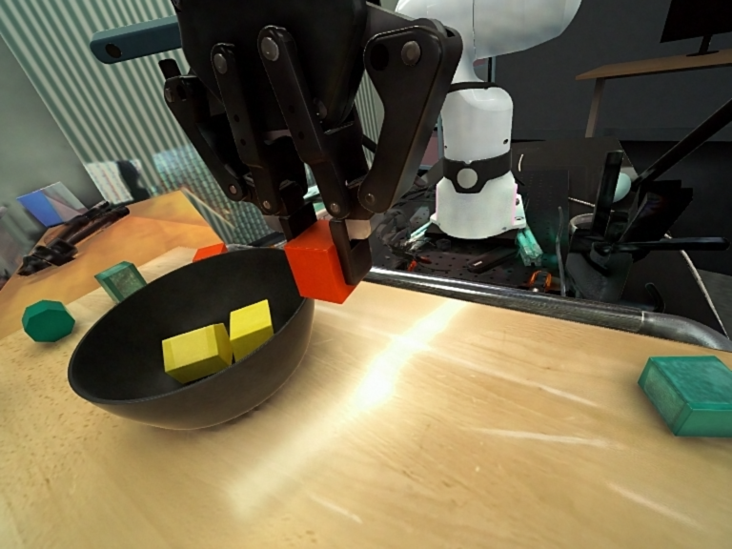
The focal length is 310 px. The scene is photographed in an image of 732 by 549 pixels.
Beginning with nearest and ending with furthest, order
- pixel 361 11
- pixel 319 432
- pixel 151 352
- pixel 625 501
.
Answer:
pixel 361 11, pixel 625 501, pixel 319 432, pixel 151 352

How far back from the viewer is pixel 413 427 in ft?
0.630

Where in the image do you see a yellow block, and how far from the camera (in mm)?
(182, 354), 238 mm

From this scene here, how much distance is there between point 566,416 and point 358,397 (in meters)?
0.128

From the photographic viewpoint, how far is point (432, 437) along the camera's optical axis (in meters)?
0.185

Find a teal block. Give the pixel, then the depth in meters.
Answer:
(681, 398), 0.156 meters

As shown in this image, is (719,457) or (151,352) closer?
(719,457)

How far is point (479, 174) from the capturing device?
517 mm

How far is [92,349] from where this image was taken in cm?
22.3

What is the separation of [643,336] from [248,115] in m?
0.281

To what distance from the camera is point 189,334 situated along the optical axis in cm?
24.4

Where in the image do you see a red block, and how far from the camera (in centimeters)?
[309,269], 15.4 centimeters

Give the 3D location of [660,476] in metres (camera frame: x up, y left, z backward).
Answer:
(-0.099, -0.144, -0.150)

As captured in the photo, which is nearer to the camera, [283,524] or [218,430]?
[283,524]

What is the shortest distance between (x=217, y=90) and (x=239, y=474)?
20.7 centimetres

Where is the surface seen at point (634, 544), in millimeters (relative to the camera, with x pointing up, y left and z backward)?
(-116, -115, -132)

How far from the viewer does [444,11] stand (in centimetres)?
42.0

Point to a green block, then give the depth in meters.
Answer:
[40, 318], 0.330 meters

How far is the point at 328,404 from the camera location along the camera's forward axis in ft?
0.710

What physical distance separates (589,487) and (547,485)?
0.019m

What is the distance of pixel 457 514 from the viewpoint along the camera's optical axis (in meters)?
0.152
